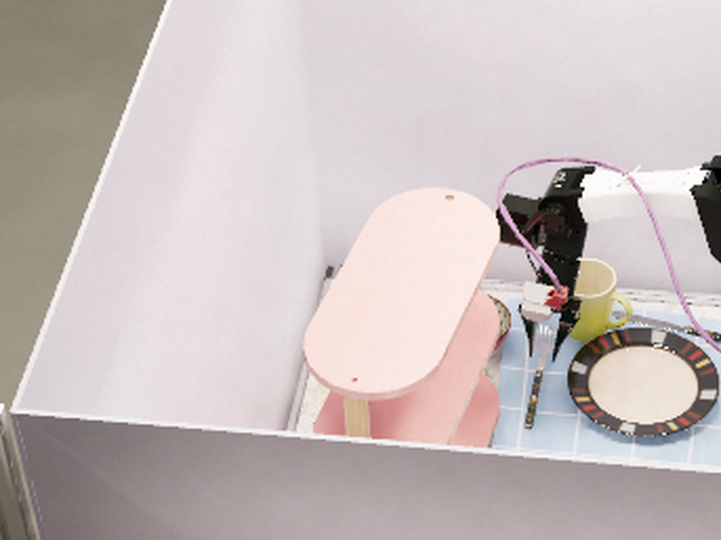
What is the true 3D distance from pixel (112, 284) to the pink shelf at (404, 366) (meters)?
roughly 0.61m
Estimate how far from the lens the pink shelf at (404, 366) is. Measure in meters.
roughly 2.56m
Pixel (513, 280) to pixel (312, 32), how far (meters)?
roughly 0.55m
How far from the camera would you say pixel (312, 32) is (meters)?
roughly 2.97m
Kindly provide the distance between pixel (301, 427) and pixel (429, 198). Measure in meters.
roughly 0.42m
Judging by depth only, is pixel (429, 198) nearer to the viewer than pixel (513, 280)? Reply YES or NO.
YES
